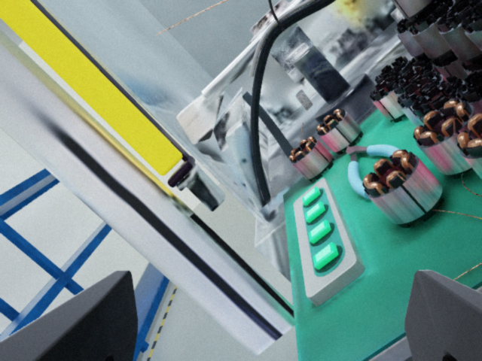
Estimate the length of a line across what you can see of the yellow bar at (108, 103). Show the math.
True size ≈ 3.3 cm
Endpoints: (98, 114), (124, 88)
Size in pixels = sqrt((124 - 98)^2 + (114 - 88)^2) = 37 px
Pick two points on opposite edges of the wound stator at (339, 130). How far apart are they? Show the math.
True size ≈ 3.6 cm
Endpoints: (326, 143), (353, 119)
Size in pixels = sqrt((353 - 326)^2 + (143 - 119)^2) = 36 px
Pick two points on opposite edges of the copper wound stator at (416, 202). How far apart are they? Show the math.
True size ≈ 3.5 cm
Endpoints: (396, 224), (438, 180)
Size in pixels = sqrt((438 - 396)^2 + (224 - 180)^2) = 61 px
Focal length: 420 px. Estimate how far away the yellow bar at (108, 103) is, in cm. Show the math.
Depth = focal length * true size / size in pixels = 420 * 3.3 / 37 = 37.5 cm
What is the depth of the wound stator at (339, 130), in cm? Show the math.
Depth = focal length * true size / size in pixels = 420 * 3.6 / 36 = 42.0 cm
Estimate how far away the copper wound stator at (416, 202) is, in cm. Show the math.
Depth = focal length * true size / size in pixels = 420 * 3.5 / 61 = 24.1 cm
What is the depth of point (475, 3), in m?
0.262
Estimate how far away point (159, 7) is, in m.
0.833
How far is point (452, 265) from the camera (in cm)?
20.6
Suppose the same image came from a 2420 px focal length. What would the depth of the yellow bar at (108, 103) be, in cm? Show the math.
Depth = focal length * true size / size in pixels = 2420 * 3.3 / 37 = 215.8 cm
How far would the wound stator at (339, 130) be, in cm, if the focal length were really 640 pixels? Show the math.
Depth = focal length * true size / size in pixels = 640 * 3.6 / 36 = 64.0 cm
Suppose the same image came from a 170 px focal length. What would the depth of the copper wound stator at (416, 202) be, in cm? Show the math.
Depth = focal length * true size / size in pixels = 170 * 3.5 / 61 = 9.8 cm
